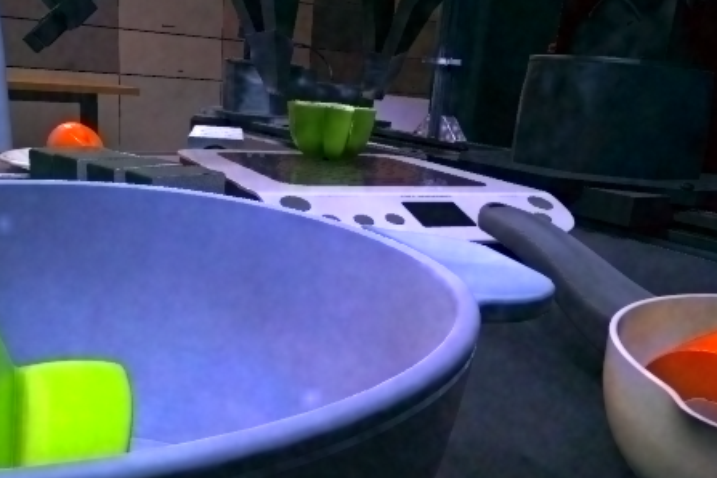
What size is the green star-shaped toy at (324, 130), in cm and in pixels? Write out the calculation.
True size ≈ 4.6 cm
Edge pixels: (288, 126), (368, 136)
Size in pixels = √((368 - 288)² + (136 - 126)²) = 81 px
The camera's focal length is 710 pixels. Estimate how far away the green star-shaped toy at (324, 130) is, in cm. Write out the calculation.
Depth = focal length · true size / size in pixels = 710 · 4.6 / 81 = 40.3 cm
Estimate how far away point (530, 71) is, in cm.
50.2
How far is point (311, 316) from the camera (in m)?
0.142
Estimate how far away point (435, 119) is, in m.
0.845
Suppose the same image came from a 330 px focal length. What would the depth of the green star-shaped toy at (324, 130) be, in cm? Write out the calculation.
Depth = focal length · true size / size in pixels = 330 · 4.6 / 81 = 18.7 cm
